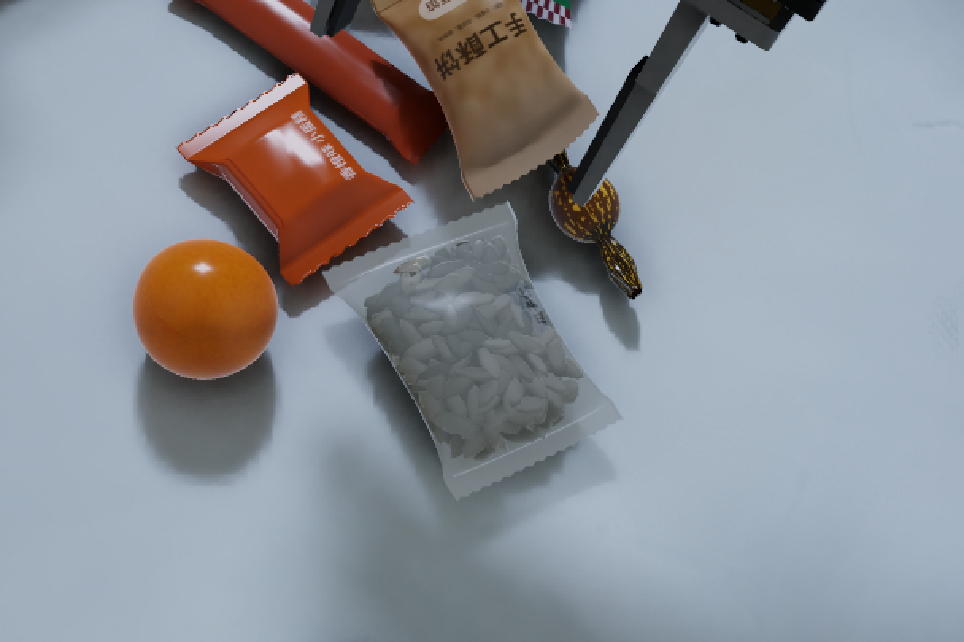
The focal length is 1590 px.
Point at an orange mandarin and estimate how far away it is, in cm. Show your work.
Pixel: (196, 328)
Edges: (131, 309), (277, 309)
Apparent size = 277 - 131 = 146 px
Physical size ~ 4.6 cm
Distance = focal length * physical size / apparent size = 1590 * 4.6 / 146 = 50.1 cm
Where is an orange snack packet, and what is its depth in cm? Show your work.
Pixel: (266, 158)
Edges: (239, 108), (352, 244)
Apparent size = sqrt((352 - 239)**2 + (244 - 108)**2) = 177 px
Physical size ~ 6.5 cm
Distance = focal length * physical size / apparent size = 1590 * 6.5 / 177 = 58.4 cm
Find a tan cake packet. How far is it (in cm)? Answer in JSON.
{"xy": [518, 91], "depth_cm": 53.9}
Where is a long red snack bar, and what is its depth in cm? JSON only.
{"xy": [291, 43], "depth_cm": 56.8}
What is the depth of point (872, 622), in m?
0.55
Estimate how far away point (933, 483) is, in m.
0.57
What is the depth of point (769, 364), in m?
0.57
